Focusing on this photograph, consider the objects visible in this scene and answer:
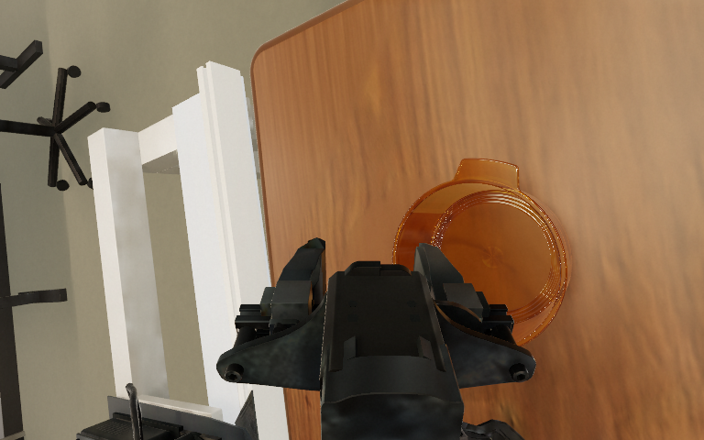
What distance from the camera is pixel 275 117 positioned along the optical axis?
1.062ft

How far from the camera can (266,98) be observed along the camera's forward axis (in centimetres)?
32.9

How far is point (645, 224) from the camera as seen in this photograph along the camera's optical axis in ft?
0.626

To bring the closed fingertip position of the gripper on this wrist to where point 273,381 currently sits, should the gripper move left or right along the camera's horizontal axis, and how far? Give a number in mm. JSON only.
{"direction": "left", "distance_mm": 33}

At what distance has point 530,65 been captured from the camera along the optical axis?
216 millimetres

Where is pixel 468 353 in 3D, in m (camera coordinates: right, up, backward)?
(0.036, -0.042, -0.129)

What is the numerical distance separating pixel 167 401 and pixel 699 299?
43.8 cm

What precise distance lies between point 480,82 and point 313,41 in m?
0.130

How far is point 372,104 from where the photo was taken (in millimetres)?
272

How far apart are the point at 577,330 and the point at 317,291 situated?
5.49 inches

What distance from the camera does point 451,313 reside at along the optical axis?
0.133 metres

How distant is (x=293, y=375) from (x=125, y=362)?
412mm

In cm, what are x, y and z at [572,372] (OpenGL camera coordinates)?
(11.2, -7.7, -21.1)

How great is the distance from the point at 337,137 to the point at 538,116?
5.12 inches

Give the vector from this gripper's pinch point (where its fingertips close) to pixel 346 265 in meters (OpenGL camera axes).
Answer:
(-0.012, -0.013, -0.099)

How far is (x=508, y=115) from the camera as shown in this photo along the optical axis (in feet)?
0.734

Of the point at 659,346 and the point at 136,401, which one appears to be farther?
the point at 136,401

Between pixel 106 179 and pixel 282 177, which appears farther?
pixel 106 179

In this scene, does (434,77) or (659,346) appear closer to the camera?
(659,346)

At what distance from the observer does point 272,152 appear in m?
0.327

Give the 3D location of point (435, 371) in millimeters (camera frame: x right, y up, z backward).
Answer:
(17, -31, -85)

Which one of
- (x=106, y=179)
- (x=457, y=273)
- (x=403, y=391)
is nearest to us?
(x=403, y=391)

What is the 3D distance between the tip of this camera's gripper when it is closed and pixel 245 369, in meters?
0.077

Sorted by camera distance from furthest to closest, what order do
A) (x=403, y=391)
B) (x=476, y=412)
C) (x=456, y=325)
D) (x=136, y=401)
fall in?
(x=136, y=401), (x=476, y=412), (x=456, y=325), (x=403, y=391)

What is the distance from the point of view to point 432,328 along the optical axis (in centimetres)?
9.7

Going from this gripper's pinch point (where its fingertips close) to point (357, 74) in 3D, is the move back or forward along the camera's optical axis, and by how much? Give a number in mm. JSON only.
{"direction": "forward", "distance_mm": 88}

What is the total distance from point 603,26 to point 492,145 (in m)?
0.073
